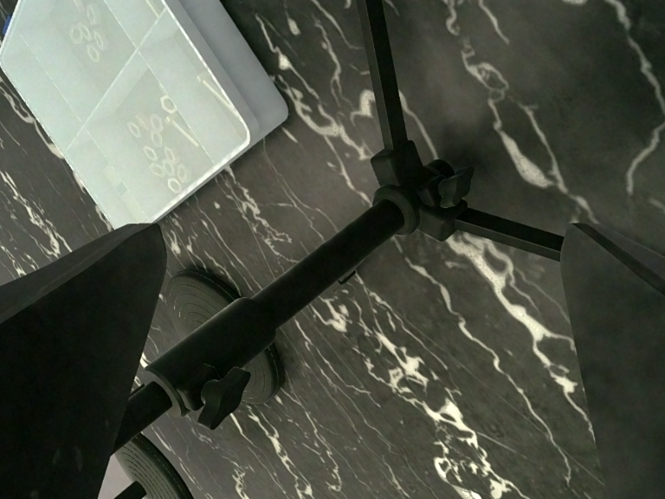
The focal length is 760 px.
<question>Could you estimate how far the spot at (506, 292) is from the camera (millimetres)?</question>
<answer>338 millimetres</answer>
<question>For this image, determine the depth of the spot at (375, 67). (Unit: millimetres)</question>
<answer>283 millimetres</answer>
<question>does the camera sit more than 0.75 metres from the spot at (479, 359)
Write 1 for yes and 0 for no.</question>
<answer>0</answer>
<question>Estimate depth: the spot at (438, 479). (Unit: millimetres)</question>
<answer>463 millimetres</answer>
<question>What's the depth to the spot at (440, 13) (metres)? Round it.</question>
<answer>0.28 metres</answer>
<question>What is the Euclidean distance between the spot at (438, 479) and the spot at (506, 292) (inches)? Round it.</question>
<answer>7 inches</answer>
